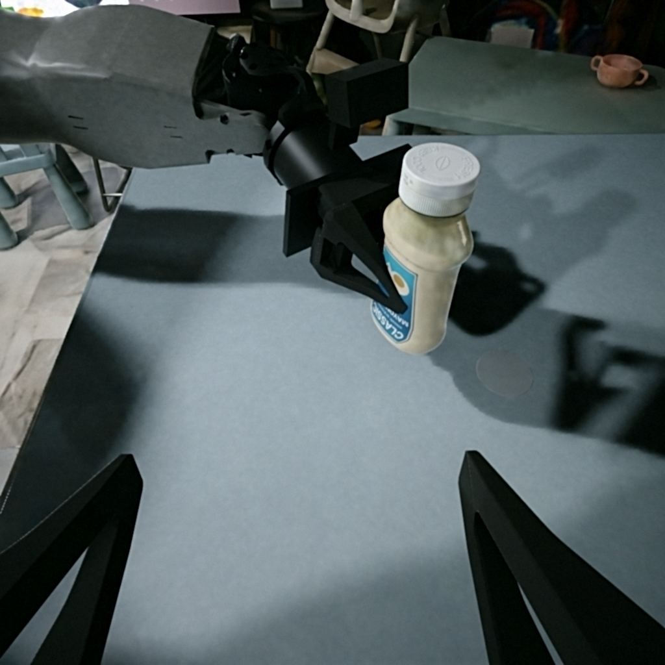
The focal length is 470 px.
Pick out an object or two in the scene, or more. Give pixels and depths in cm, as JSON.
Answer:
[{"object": "pink cup", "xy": [608, 69], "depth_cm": 128.7}, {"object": "bottle", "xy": [421, 240], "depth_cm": 25.9}]

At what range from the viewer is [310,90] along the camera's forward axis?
338 millimetres

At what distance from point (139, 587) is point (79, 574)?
209 millimetres

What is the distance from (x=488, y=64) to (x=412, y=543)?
1.53 metres

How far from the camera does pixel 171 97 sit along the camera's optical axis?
0.34 metres

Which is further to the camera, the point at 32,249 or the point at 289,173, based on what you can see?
the point at 32,249

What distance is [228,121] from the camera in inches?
13.96

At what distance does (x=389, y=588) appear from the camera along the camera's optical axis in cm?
28.9

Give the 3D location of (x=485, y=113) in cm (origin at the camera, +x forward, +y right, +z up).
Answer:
(123.4, 40.5, 57.8)

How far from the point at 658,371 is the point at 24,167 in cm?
173.4

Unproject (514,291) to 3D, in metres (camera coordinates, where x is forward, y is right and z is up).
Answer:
(0.451, 0.175, 0.040)

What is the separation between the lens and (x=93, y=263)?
1.57 m

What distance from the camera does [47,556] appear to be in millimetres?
90

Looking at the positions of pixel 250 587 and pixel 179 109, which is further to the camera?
pixel 179 109

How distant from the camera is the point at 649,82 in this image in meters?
1.34

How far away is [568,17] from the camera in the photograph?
1572 millimetres

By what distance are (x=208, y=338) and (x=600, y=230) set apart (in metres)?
0.43

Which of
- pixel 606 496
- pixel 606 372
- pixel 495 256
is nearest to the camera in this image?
pixel 606 496
